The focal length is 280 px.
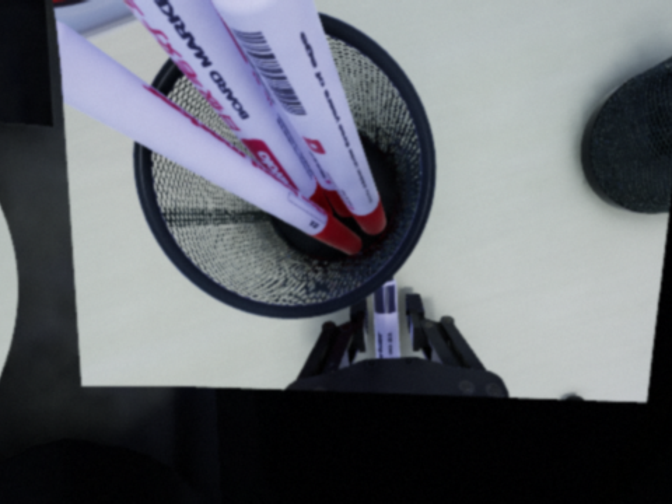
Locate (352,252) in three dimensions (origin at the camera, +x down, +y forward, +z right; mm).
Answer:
(0, 176, 13)

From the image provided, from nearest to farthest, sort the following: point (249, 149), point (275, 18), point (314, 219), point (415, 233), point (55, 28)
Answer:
point (55, 28) → point (275, 18) → point (415, 233) → point (249, 149) → point (314, 219)

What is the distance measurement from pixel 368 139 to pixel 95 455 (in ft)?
0.582

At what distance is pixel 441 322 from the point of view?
0.142m

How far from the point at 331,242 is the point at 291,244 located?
42mm

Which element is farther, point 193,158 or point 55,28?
point 193,158

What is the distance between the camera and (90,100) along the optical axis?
0.232 ft

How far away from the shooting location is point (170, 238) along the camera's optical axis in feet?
0.317

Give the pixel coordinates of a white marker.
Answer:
(97,88)

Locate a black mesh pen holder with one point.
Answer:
(403, 242)

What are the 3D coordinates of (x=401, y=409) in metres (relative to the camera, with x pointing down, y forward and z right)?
(0.010, 0.018, 0.004)

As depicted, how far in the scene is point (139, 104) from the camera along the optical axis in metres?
0.076

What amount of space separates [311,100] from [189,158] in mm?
43

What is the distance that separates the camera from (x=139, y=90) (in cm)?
7.5

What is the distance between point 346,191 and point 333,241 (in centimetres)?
4.6

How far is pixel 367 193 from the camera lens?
12.2 cm

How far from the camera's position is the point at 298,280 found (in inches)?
5.14

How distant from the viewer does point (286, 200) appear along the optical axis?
119 millimetres

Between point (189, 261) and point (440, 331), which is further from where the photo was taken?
point (440, 331)
